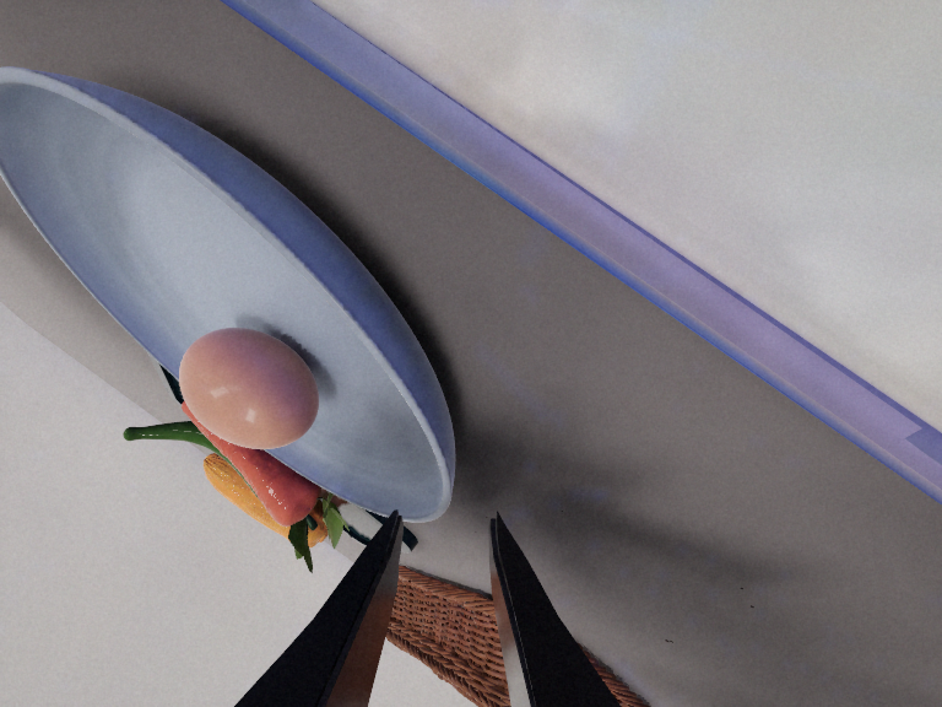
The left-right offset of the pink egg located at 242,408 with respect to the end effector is 73 mm to the left.
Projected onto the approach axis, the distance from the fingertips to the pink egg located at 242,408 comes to 34 mm.
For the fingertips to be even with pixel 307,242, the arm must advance 13 mm.
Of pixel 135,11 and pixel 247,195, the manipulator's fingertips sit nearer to pixel 247,195.
